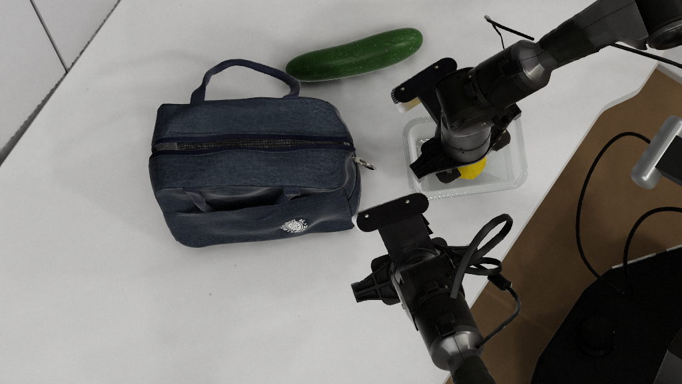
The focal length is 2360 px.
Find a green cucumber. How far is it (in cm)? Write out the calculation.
Location: (310, 68)
Edges: (350, 41), (359, 74)
Size in the image = √((359 - 350)² + (74 - 41)²) = 34 px
Real size ≈ 4.2 cm
Depth = focal length · real size / size in the image = 2360 · 4.2 / 34 = 291.5 cm
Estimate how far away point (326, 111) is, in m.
2.702
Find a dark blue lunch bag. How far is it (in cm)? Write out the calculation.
Location: (254, 163)
Edges: (148, 161), (352, 138)
Size in the image = √((352 - 148)² + (161 - 138)²) = 205 px
Real size ≈ 23.5 cm
Depth = focal length · real size / size in the image = 2360 · 23.5 / 205 = 270.5 cm
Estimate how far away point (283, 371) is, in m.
2.802
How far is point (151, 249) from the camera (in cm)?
284.9
